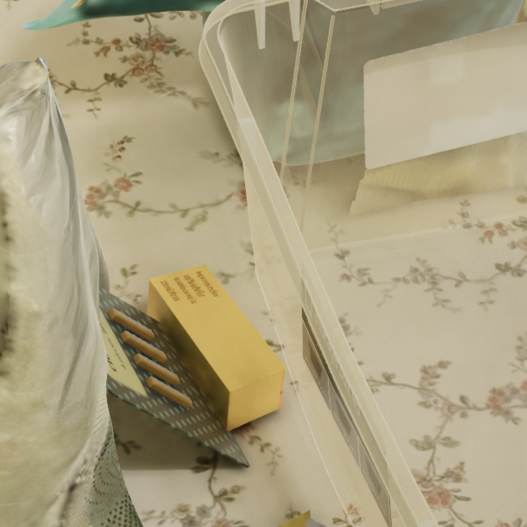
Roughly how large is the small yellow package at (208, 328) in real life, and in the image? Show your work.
Physical size ≈ 12.0 cm
Edges: (170, 273), (266, 413)
Size in pixels = √((266 - 170)² + (413 - 273)²) = 170 px
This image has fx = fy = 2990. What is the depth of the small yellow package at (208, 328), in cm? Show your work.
Depth = focal length × physical size / size in pixels = 2990 × 12.0 / 170 = 211.1 cm
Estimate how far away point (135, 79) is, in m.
2.291
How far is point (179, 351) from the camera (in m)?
2.085
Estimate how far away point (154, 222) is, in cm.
219.2
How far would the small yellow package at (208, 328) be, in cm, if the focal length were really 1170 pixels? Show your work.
Depth = focal length × physical size / size in pixels = 1170 × 12.0 / 170 = 82.6 cm
